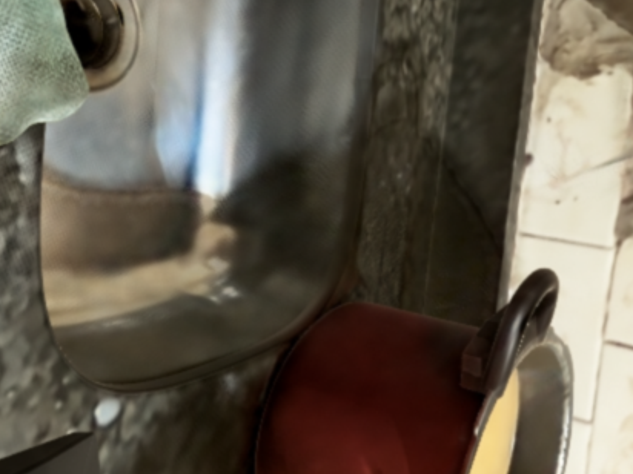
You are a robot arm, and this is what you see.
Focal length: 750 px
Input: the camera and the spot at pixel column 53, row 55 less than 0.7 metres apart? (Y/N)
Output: Y.
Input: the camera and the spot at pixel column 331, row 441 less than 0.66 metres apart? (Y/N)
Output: Y.
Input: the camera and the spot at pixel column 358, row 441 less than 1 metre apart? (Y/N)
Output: Y.
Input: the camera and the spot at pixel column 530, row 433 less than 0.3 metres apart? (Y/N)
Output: N.
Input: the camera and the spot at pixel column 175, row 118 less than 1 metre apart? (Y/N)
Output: Y.
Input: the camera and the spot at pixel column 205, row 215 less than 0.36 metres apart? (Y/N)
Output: N.
